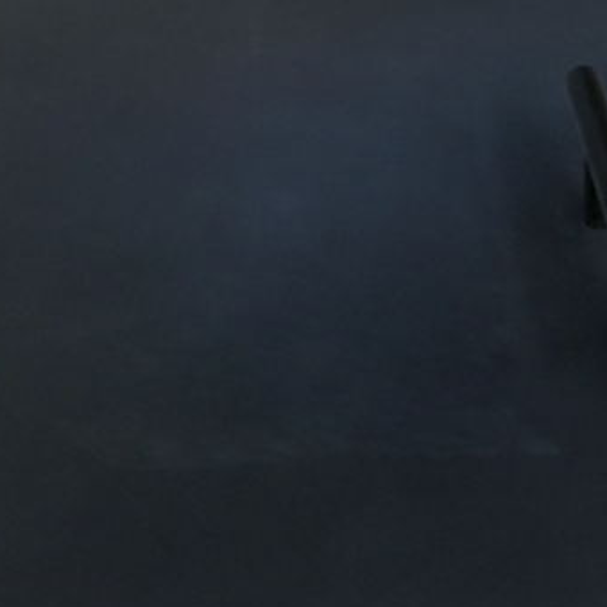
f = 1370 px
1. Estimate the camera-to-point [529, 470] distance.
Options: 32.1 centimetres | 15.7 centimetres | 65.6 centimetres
32.1 centimetres
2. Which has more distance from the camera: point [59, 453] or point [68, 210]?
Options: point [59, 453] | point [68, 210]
point [68, 210]
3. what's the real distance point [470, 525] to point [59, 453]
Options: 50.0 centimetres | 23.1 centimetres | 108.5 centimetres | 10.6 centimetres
10.6 centimetres
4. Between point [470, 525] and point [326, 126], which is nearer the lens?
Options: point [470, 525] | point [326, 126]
point [470, 525]
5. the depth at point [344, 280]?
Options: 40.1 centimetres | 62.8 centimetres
40.1 centimetres
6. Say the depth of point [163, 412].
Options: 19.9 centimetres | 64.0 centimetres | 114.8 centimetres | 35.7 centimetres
35.7 centimetres
